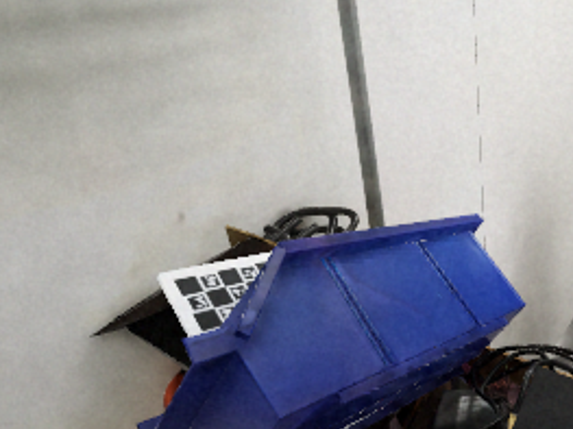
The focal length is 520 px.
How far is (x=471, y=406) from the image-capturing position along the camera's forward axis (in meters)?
0.48

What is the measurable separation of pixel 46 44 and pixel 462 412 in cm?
50.9

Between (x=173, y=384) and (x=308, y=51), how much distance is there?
17.34 inches

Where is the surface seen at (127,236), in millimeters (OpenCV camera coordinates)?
(-145, 16, 662)

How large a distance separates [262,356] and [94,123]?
13.05 inches

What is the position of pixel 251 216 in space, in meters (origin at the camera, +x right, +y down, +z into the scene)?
(-0.026, -0.003, 0.756)

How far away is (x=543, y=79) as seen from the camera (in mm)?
1257

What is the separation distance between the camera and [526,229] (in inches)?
53.73

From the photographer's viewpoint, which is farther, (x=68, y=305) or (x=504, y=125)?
(x=504, y=125)

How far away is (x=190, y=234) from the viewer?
2.322 feet

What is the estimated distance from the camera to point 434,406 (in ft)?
1.93

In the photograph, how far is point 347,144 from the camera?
837mm

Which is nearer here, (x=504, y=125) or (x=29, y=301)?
(x=29, y=301)

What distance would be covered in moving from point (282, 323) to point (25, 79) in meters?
0.33

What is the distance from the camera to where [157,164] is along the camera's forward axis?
0.66 meters

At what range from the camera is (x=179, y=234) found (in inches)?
27.52
